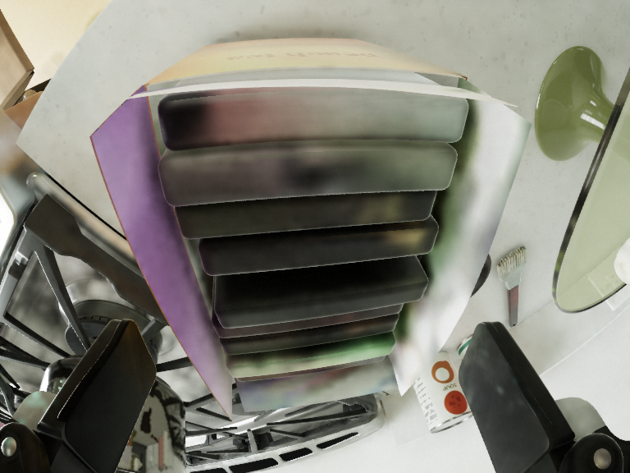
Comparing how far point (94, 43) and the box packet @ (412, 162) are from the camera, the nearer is the box packet @ (412, 162).
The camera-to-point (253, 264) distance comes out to 9.0 centimeters.
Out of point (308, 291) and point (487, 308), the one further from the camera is point (487, 308).
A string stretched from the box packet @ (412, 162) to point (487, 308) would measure 39.6 centimeters.
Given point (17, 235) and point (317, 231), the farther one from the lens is point (17, 235).
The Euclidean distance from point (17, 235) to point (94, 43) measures 15.8 centimeters.
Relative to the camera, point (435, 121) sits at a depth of 7.0 centimeters.
